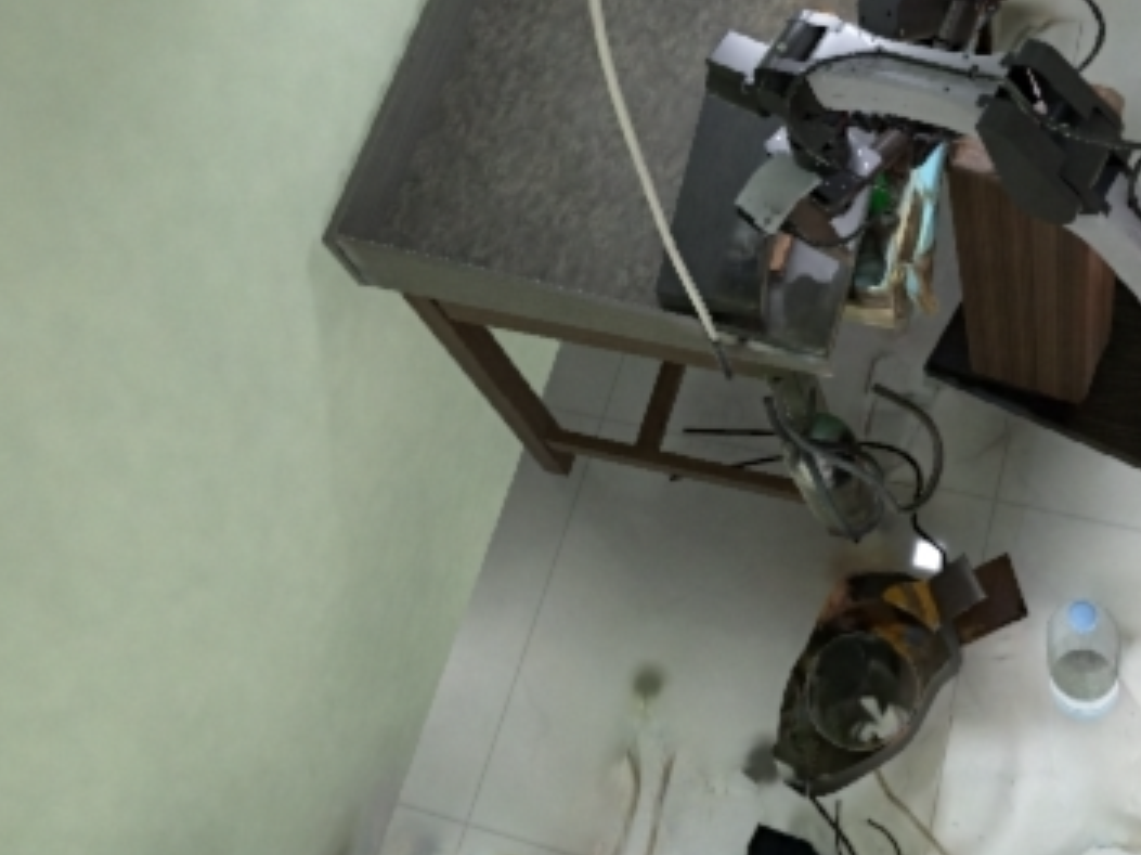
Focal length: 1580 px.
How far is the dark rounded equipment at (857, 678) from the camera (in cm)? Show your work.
Physical span ~ 36.5 cm
Edges: (777, 766), (968, 559)
Span in pixels = sqrt((968 - 777)**2 + (766 - 559)**2) = 282 px
Depth = focal length * physical span / span in pixels = 1580 * 36.5 / 282 = 204.5 cm
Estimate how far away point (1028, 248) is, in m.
1.868
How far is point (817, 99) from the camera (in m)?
1.363
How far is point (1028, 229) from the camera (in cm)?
182.6
